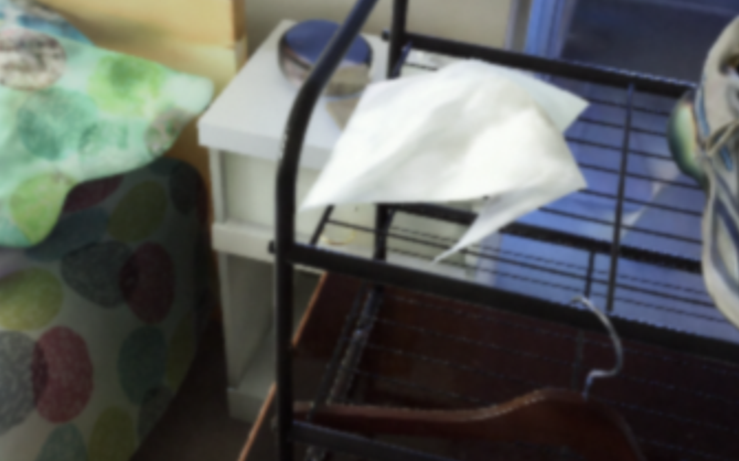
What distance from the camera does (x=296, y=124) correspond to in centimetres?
56.4

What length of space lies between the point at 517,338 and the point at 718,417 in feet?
0.672

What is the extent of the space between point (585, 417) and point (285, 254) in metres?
0.218

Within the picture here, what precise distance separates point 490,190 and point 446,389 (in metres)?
0.364

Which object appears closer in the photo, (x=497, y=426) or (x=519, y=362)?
(x=497, y=426)

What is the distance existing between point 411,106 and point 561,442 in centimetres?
25.0

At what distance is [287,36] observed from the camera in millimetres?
1564

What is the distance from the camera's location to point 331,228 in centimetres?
153.6

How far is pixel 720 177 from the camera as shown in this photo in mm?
625

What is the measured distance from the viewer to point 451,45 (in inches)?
31.78

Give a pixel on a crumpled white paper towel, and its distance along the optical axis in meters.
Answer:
(378, 151), 0.655 meters

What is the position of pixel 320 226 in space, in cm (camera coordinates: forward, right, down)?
(62.3, -3.1, -0.3)

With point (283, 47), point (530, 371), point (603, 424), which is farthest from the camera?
point (283, 47)

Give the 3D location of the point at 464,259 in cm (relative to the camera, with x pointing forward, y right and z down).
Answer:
(149.4, 14.6, 4.4)

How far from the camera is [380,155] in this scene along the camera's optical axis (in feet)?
2.138

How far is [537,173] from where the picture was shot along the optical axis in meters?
0.625

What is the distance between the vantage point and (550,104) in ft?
2.358

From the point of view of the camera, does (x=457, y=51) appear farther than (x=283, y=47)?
No

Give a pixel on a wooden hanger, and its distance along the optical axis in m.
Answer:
(590, 442), 0.632 m
